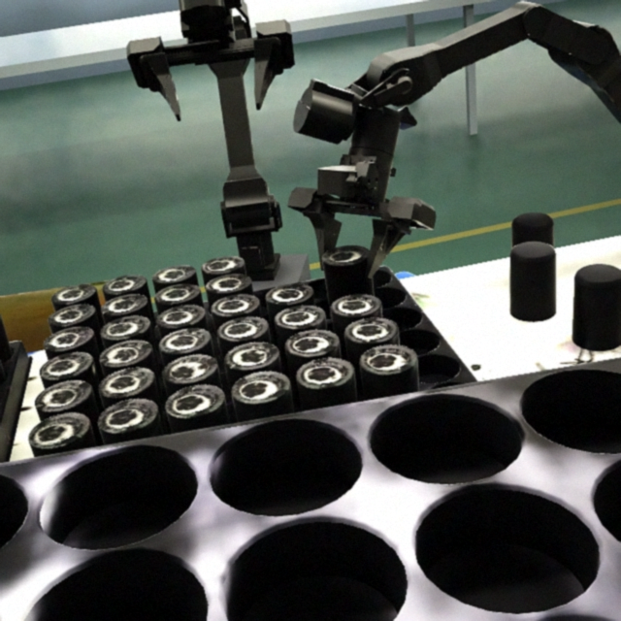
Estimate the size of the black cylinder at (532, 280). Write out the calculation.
Actual span ≈ 10.6 cm
Edges: (532, 241), (532, 321)
Apparent span = 321 − 241 = 80 px
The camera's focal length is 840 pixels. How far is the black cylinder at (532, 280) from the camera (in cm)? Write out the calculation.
Distance = focal length × actual span / apparent span = 840 × 10.6 / 80 = 111.3 cm
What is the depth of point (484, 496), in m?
0.326
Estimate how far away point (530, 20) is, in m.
1.026
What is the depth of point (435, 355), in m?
1.012
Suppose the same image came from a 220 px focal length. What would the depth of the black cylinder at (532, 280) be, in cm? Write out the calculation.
Distance = focal length × actual span / apparent span = 220 × 10.6 / 80 = 29.1 cm
